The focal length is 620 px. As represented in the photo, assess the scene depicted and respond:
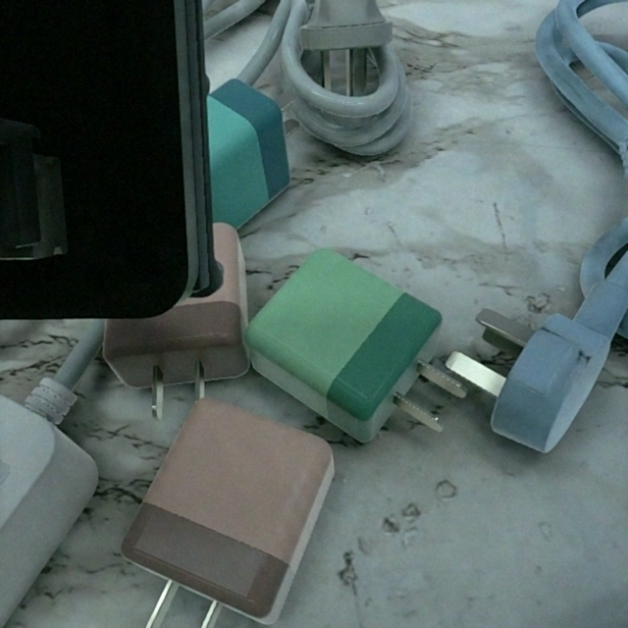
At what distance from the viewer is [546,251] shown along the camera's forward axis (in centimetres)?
22.0

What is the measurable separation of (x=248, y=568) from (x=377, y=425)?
0.182ft

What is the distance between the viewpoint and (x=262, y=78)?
27.8 centimetres

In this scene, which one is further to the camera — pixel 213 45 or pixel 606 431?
pixel 213 45

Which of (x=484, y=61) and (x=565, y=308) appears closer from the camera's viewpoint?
(x=565, y=308)

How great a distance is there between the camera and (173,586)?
15.7 cm

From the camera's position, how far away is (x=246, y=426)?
16.5cm

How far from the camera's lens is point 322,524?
17.7cm

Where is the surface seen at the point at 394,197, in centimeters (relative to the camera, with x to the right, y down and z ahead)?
(3.1, -4.4, 23.8)

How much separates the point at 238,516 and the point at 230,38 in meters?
0.229

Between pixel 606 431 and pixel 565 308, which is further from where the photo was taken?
pixel 565 308

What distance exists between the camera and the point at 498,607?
0.164 metres

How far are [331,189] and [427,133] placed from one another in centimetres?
4.8

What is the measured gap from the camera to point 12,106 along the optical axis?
0.062 metres

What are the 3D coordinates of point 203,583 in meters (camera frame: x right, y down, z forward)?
(-0.026, 0.063, 0.146)

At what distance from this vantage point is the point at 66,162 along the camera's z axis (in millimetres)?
61

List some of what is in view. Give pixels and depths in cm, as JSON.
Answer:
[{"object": "brown plug", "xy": [210, 485], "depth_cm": 15.8}, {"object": "green plug", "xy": [311, 329], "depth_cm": 17.9}]

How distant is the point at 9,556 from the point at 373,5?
8.15 inches
